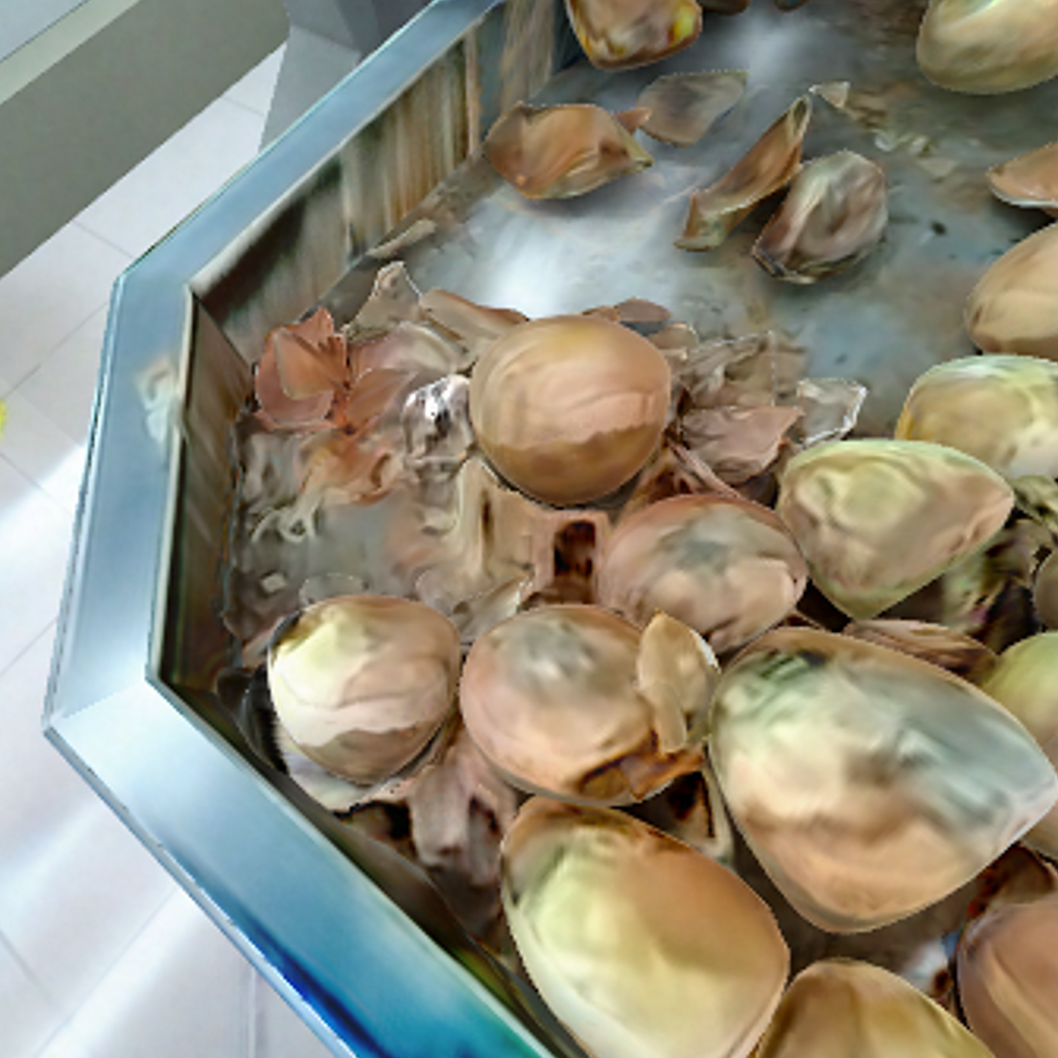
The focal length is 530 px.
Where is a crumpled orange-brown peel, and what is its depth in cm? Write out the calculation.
Location: (574, 133)
Opposite edges: (482, 149), (651, 156)
Apparent size = sqrt((651 - 482)**2 + (156 - 149)**2) = 169 px
Actual size ~ 11.9 cm
Depth = focal length * actual size / apparent size = 530 * 11.9 / 169 = 37.3 cm
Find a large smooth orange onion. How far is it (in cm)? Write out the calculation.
Location: (543, 429)
Opposite edges: (473, 373), (657, 441)
Apparent size = sqrt((657 - 473)**2 + (441 - 373)**2) = 196 px
Actual size ~ 9.0 cm
Depth = focal length * actual size / apparent size = 530 * 9.0 / 196 = 24.3 cm
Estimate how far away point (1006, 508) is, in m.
0.20
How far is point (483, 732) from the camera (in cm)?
18.4
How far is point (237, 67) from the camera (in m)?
1.63
